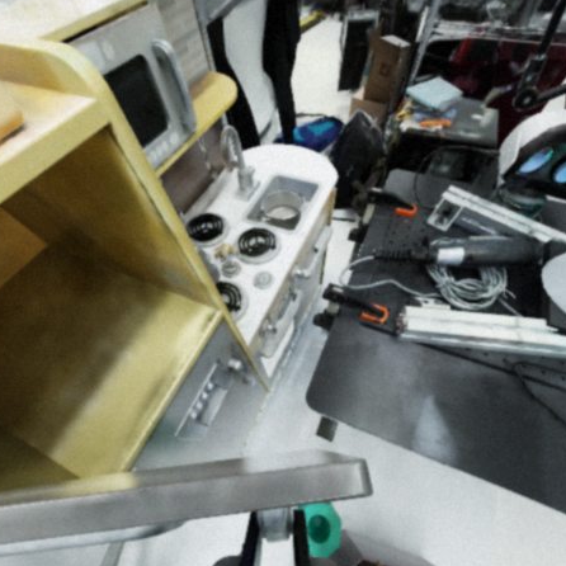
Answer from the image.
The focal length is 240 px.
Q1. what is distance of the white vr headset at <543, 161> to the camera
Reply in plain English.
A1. I'd say 456 mm.

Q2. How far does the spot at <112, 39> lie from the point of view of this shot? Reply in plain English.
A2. Close to 399 mm.

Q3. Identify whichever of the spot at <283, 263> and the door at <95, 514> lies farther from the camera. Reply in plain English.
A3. My answer is the spot at <283, 263>.

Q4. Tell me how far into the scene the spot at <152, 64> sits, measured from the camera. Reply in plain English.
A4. 458 mm from the camera.

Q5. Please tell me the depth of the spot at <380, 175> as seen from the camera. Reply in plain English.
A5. Close to 1399 mm.

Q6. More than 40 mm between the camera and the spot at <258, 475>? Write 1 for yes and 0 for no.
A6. 1

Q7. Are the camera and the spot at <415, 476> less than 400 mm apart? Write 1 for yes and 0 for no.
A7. 0

